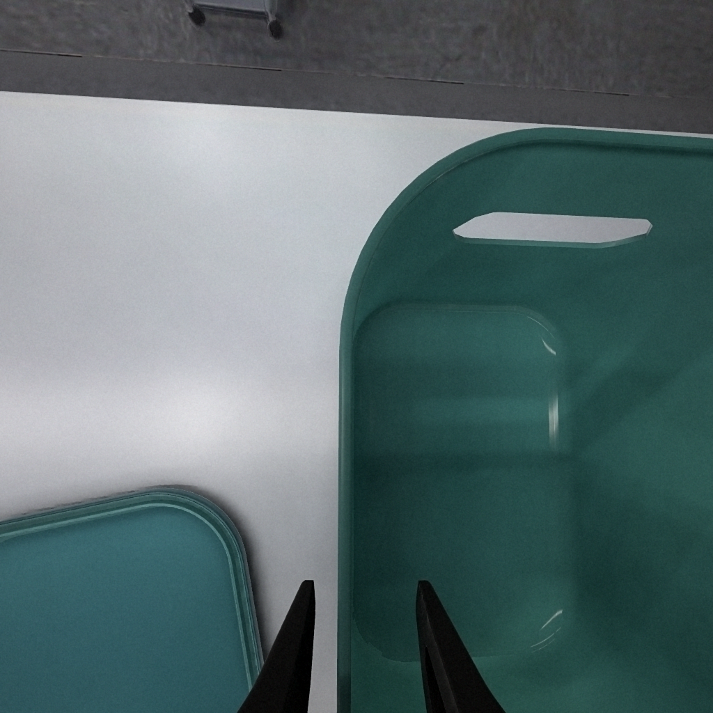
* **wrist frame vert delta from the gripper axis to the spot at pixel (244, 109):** 17 centimeters up
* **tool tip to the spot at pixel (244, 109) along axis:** 21 centimeters
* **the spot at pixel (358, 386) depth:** 22 centimeters
